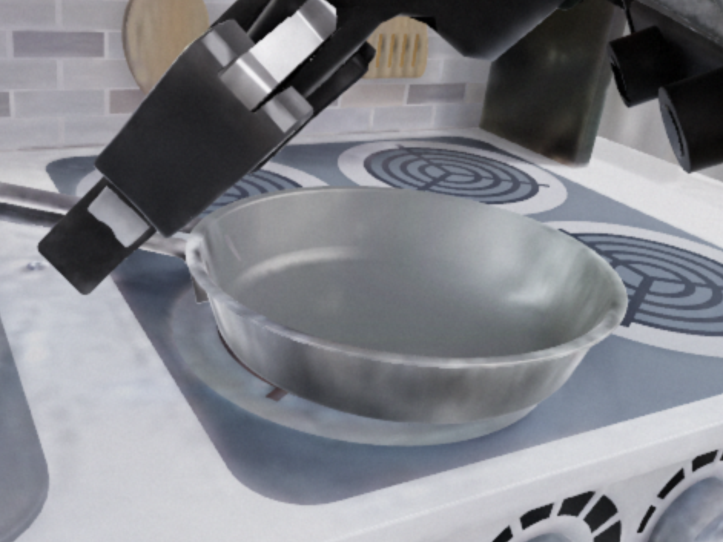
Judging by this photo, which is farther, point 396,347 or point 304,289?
point 304,289

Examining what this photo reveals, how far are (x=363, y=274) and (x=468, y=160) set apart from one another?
18.8 centimetres

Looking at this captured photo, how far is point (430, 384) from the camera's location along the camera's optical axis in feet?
0.613

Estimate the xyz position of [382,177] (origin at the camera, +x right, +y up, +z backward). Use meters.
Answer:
(0.011, 0.047, -0.400)

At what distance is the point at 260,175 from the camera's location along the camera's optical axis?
38.0 cm

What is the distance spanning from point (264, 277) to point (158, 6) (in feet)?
0.580

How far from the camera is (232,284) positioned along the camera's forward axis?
0.251 metres

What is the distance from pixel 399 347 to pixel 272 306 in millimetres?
43

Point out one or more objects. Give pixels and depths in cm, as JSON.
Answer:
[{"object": "frying pan", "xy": [356, 260], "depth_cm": 28.7}]

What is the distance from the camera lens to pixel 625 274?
0.324 metres

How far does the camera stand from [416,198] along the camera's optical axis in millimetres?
289

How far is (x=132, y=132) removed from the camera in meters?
0.175

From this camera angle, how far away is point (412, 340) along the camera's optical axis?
238mm

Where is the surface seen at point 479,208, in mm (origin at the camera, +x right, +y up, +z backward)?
(41, 22, -283)

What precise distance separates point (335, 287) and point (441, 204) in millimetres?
52

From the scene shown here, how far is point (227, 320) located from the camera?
0.673 feet

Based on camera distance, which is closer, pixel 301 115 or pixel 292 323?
pixel 301 115

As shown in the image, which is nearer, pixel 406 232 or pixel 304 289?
pixel 304 289
